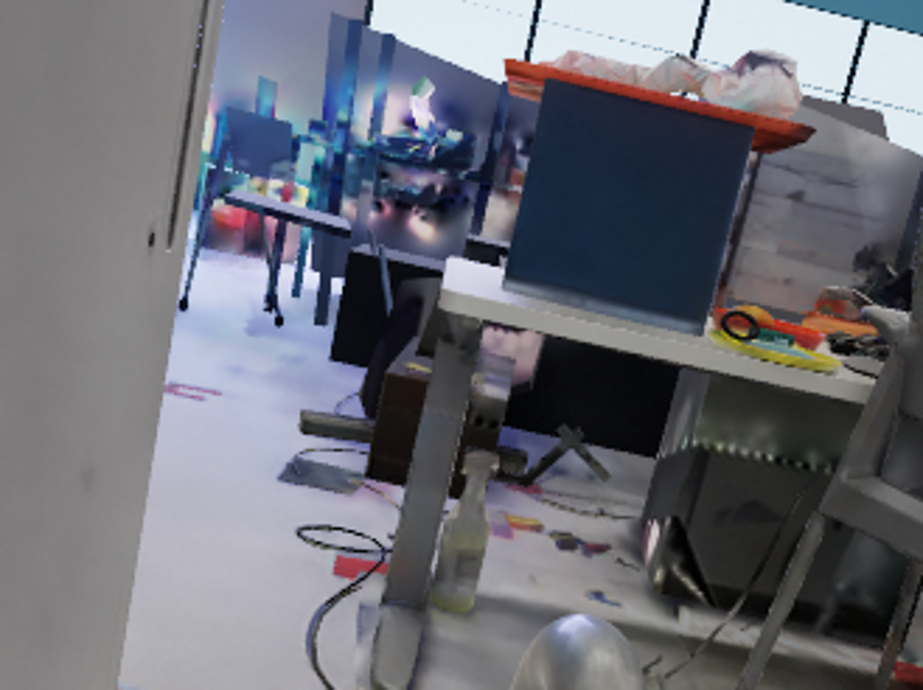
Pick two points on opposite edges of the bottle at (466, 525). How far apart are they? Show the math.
Real span: about 28.2 cm
Opposite edges: (450, 611), (482, 450)
Apparent span = sqrt((482 - 450)^2 + (611 - 450)^2) = 164 px
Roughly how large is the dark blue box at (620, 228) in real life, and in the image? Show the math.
Real span: about 26.8 cm
Opposite edges: (600, 314), (650, 101)
Apparent span = sqrt((650 - 600)^2 + (314 - 101)^2) = 219 px
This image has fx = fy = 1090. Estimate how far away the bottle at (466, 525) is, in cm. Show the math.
Depth = focal length * real span / apparent span = 1090 * 28.2 / 164 = 187.4 cm
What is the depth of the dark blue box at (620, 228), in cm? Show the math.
Depth = focal length * real span / apparent span = 1090 * 26.8 / 219 = 133.4 cm
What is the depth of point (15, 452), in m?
0.228
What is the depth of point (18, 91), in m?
0.195
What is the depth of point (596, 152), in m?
1.374
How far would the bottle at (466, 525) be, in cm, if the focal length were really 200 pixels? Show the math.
Depth = focal length * real span / apparent span = 200 * 28.2 / 164 = 34.4 cm
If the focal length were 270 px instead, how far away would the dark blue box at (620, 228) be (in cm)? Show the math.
Depth = focal length * real span / apparent span = 270 * 26.8 / 219 = 33.0 cm
